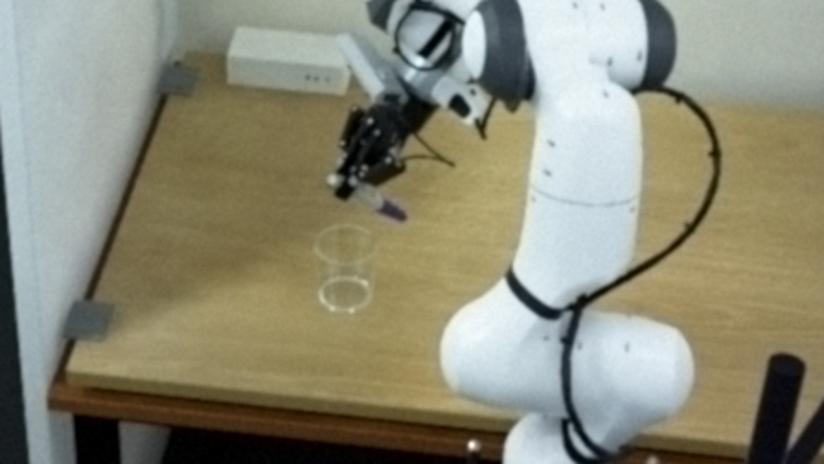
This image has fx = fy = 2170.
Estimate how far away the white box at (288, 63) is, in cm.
342.1
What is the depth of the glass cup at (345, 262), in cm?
283.6
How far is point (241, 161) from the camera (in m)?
3.097
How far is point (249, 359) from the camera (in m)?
2.747
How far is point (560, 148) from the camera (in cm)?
210.6
